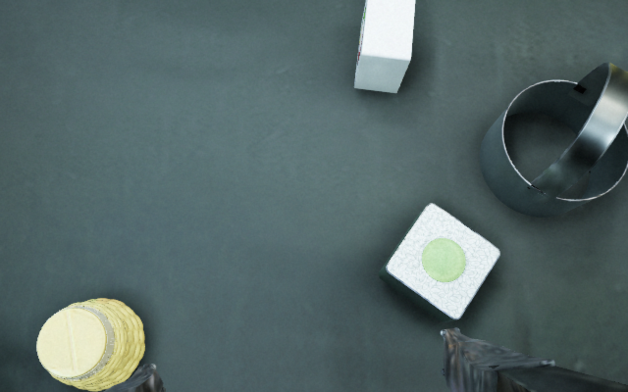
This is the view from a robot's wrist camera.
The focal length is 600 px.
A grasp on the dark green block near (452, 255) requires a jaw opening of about 3.8 cm.
